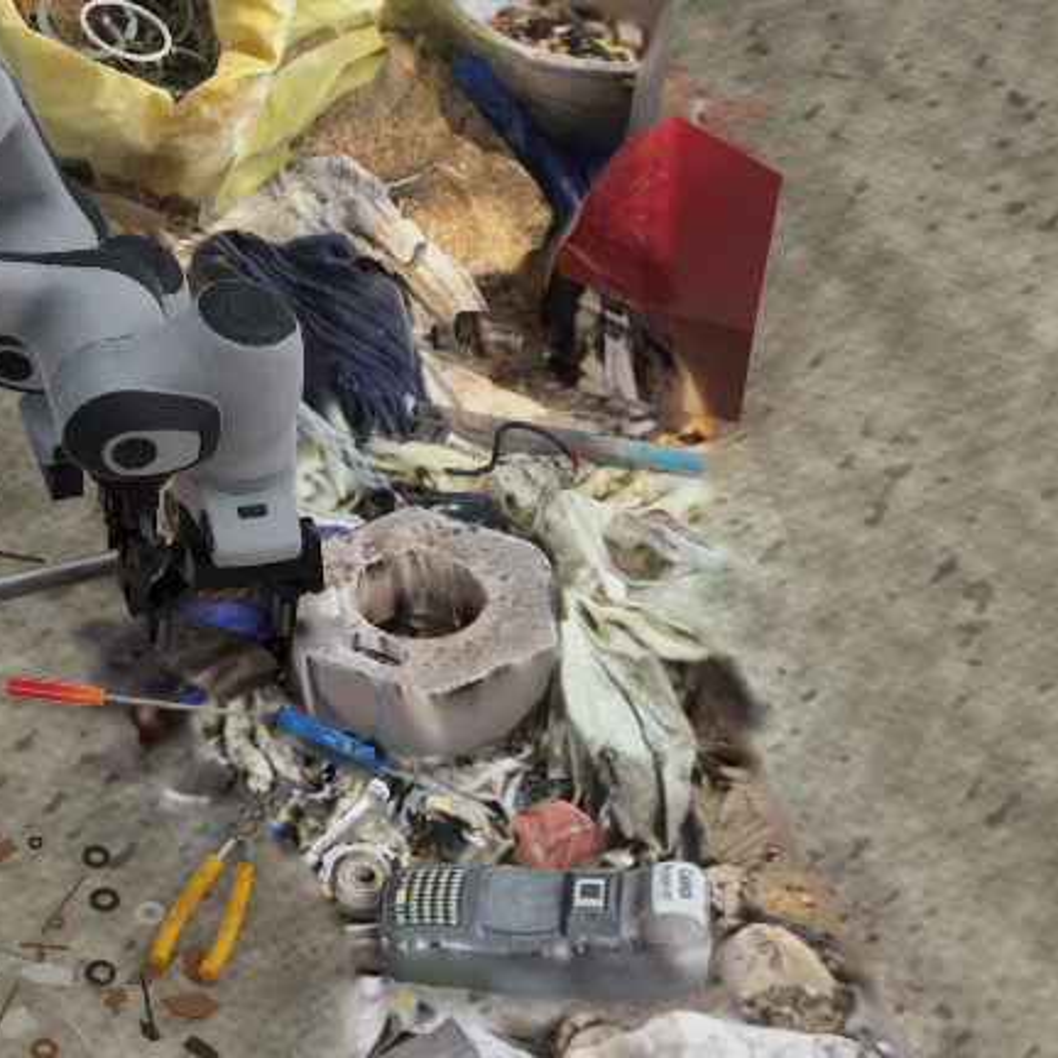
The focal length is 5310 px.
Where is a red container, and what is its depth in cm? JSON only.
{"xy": [618, 304], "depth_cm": 453.9}
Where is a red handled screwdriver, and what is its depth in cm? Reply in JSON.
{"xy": [55, 689], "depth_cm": 430.3}
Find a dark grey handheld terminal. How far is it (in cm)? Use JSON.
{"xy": [498, 909], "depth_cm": 408.9}
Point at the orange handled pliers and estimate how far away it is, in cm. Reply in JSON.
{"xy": [246, 819], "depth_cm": 421.4}
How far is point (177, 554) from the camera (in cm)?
387.5
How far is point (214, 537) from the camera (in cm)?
377.2
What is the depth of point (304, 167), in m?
4.737
